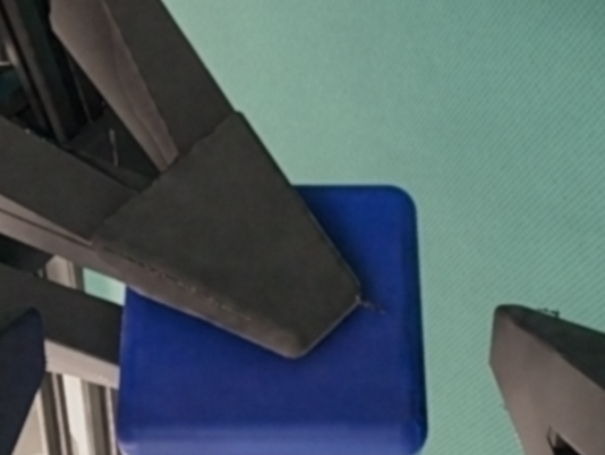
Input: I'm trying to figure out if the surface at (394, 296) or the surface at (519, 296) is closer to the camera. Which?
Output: surface at (394, 296)
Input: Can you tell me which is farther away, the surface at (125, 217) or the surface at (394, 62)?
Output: surface at (394, 62)
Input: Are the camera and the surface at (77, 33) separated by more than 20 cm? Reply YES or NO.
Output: NO
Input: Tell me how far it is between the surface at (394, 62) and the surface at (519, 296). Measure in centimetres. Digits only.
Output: 7.5
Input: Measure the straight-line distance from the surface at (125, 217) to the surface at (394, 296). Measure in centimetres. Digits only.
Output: 3.8
